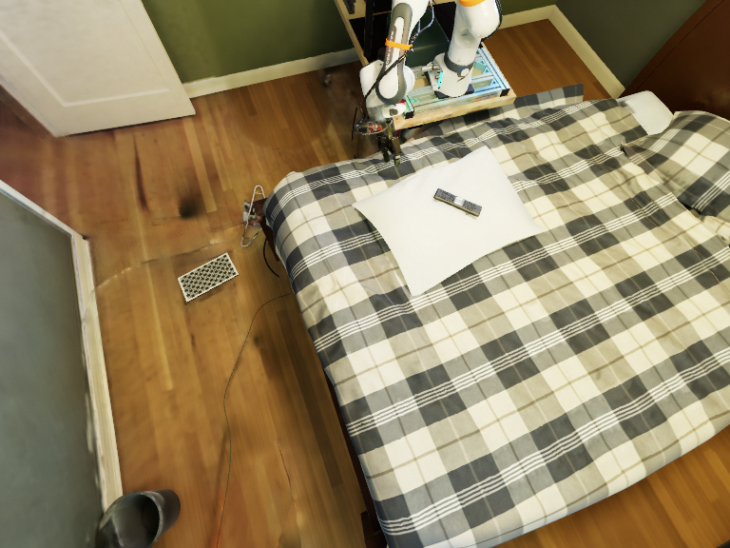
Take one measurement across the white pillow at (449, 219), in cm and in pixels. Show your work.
Actual span ≈ 42.8 cm
Edges: (424, 170), (471, 262)
Span in pixels = sqrt((471 - 424)^2 + (262 - 170)^2) = 103 px
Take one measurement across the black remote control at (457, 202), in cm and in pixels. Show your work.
Actual span ≈ 18.3 cm
Edges: (435, 192), (479, 212)
Span in pixels = sqrt((479 - 435)^2 + (212 - 192)^2) = 48 px
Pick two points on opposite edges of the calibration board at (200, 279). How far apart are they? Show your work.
Actual span ≈ 29.5 cm
Edges: (182, 290), (232, 263)
Span in pixels = sqrt((232 - 182)^2 + (290 - 263)^2) = 57 px
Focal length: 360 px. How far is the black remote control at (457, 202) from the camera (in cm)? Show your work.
Distance from the camera = focal length * actual span / span in pixels = 360 * 18.3 / 48 = 137.2 cm
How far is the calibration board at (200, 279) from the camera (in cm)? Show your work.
Distance from the camera = focal length * actual span / span in pixels = 360 * 29.5 / 57 = 186.3 cm
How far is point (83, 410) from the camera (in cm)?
159.1
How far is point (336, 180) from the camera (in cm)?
150.5
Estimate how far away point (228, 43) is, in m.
2.270
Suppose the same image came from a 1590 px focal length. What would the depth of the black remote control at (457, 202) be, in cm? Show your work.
Distance from the camera = focal length * actual span / span in pixels = 1590 * 18.3 / 48 = 606.2 cm
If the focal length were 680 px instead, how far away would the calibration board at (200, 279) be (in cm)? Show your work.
Distance from the camera = focal length * actual span / span in pixels = 680 * 29.5 / 57 = 351.9 cm
